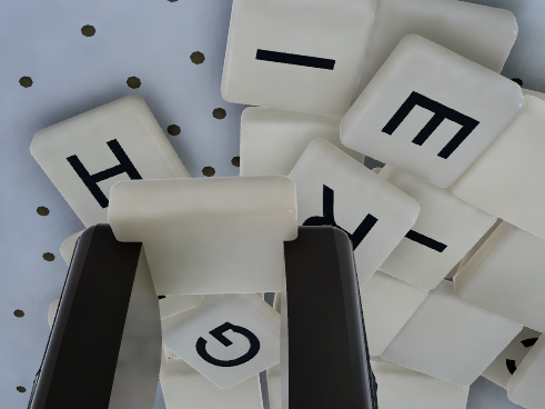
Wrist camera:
checking depth order, the spot at pixel x=44, y=11 or the spot at pixel x=454, y=407 nearer the camera?
The nearer to the camera, of the spot at pixel x=44, y=11 and the spot at pixel x=454, y=407, is the spot at pixel x=44, y=11.
Depth estimate for the spot at pixel x=103, y=272, please.
The distance from the camera to the spot at pixel x=103, y=272 is 3.1 inches.
For this image, determine the depth of the spot at pixel x=114, y=310.
Looking through the camera, the spot at pixel x=114, y=310 is about 2.9 inches away.
Estimate the distance between the camera and the spot at pixel x=458, y=12.
The distance between the lens and the spot at pixel x=458, y=12 is 4.0 inches.
If I'm looking through this camera, how far away is the spot at pixel x=187, y=91?
Judging by eye, the spot at pixel x=187, y=91 is 4.6 inches from the camera.
Kindly provide the distance between the spot at pixel x=103, y=272 and the spot at pixel x=454, y=407.
The spot at pixel x=103, y=272 and the spot at pixel x=454, y=407 are 3.8 inches apart.
For this image, determine the depth of the spot at pixel x=486, y=97.
The picture puts the spot at pixel x=486, y=97 at a depth of 4.1 inches.
For the log: distance between the spot at pixel x=486, y=97 and the spot at pixel x=114, y=310?
The spot at pixel x=486, y=97 and the spot at pixel x=114, y=310 sit about 2.3 inches from each other.
